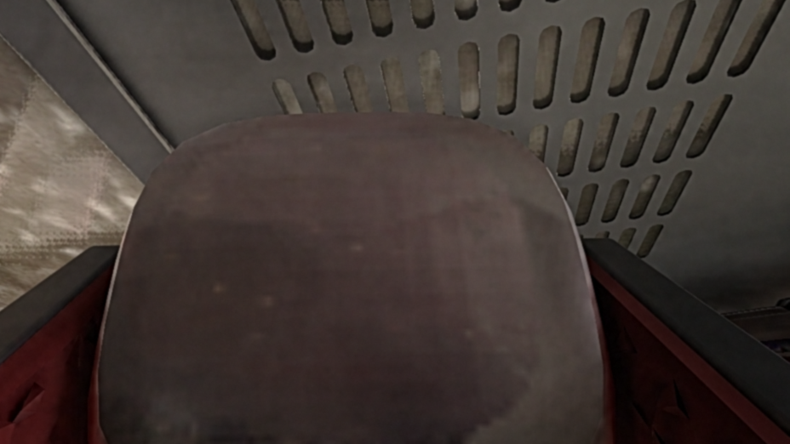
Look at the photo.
vertical aim offset for the dark grey side panel near 129,9, gripper frame: Up: 38 millimeters
the dark grey side panel near 129,9 horizontal side vs hand: Left
fingers to the dark grey side panel near 129,9 forward along the gripper's pointing direction: 29 millimeters
